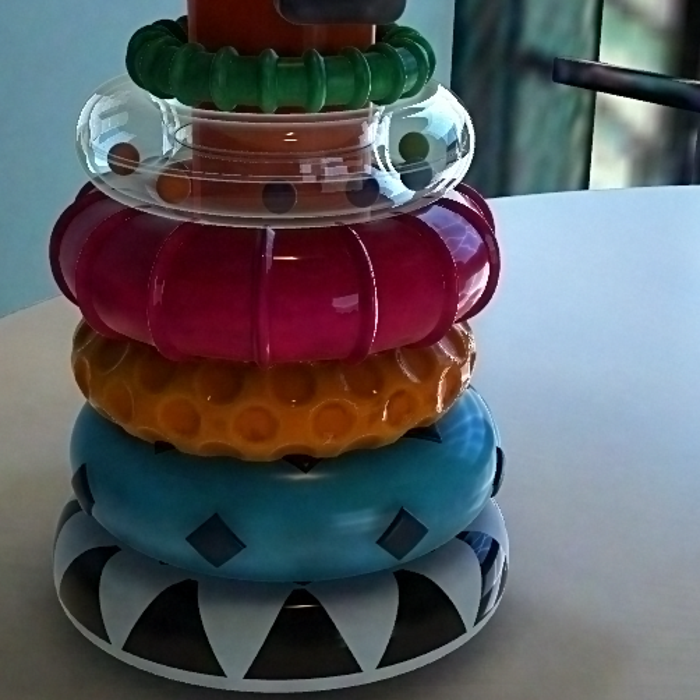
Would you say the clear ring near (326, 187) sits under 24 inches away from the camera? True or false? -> true
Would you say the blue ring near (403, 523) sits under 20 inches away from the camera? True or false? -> true
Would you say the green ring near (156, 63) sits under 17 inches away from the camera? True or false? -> true
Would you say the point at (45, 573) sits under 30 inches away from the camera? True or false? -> true
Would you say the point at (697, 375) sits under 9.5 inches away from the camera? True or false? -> false
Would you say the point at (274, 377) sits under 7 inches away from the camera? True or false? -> false
